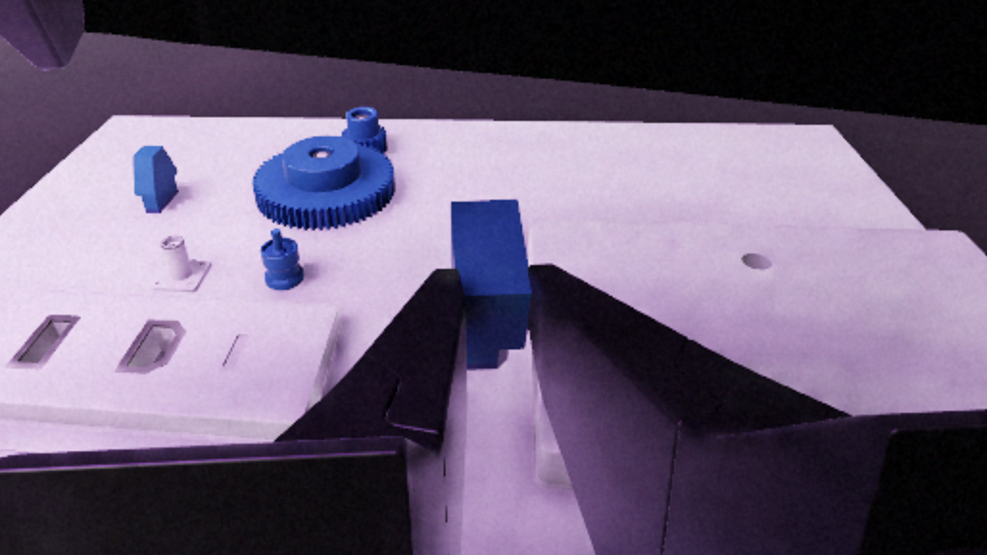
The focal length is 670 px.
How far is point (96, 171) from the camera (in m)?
0.330
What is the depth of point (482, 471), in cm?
18.0
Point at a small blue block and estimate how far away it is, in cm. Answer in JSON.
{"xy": [160, 191], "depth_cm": 29.1}
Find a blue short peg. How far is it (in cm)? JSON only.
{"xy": [288, 273], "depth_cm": 24.5}
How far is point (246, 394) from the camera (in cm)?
19.5
